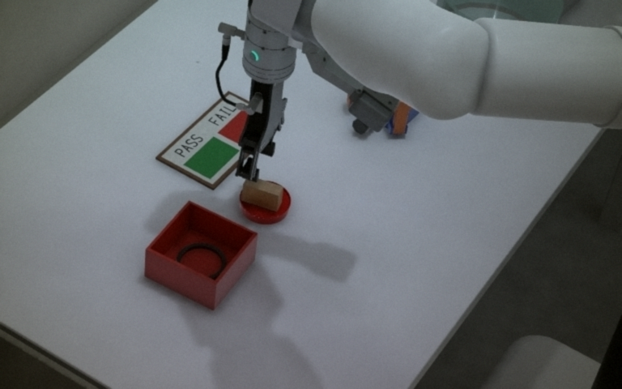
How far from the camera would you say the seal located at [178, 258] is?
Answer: 166 cm
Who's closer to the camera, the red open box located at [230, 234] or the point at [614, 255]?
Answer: The red open box located at [230, 234]
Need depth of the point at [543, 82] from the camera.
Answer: 123 cm
